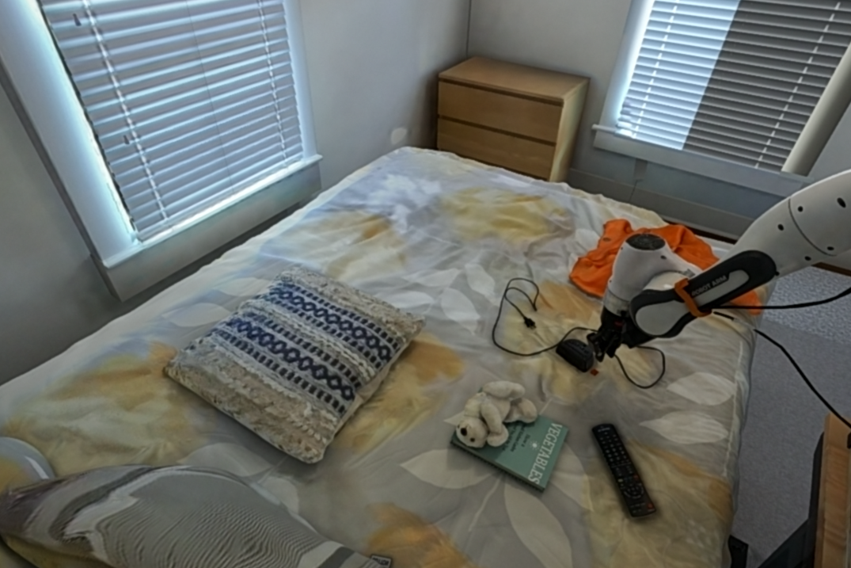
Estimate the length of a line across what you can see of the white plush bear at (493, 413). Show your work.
Real size ≈ 18.3 cm
Opposite edges: (459, 439), (524, 392)
Size in the image = √((524 - 459)² + (439 - 392)²) = 80 px
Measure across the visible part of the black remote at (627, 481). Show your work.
Real size ≈ 21.1 cm
Opposite edges: (599, 424), (645, 516)
Size in the image = √((645 - 599)² + (516 - 424)²) = 103 px
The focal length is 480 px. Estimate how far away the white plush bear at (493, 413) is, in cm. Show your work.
Depth = focal length × real size / size in the image = 480 × 18.3 / 80 = 109.8 cm
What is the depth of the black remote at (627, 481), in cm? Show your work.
Depth = focal length × real size / size in the image = 480 × 21.1 / 103 = 98.3 cm
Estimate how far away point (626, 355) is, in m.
1.30
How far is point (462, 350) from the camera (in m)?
1.32
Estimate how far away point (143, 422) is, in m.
1.12
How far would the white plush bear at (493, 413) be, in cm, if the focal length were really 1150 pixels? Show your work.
Depth = focal length × real size / size in the image = 1150 × 18.3 / 80 = 263.1 cm
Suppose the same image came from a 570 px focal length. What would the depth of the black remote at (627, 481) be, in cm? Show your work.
Depth = focal length × real size / size in the image = 570 × 21.1 / 103 = 116.8 cm
